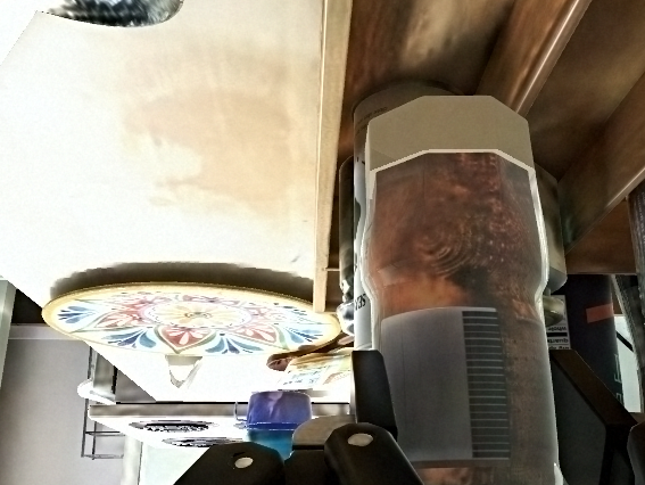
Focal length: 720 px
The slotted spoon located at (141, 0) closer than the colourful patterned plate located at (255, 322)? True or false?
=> true
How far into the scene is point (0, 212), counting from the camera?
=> 45.9 cm
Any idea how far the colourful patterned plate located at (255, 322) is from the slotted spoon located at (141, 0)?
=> 48.6 cm
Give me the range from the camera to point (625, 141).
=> 30.1 cm
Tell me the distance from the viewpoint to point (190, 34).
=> 28.4 cm
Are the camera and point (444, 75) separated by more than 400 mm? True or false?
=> false
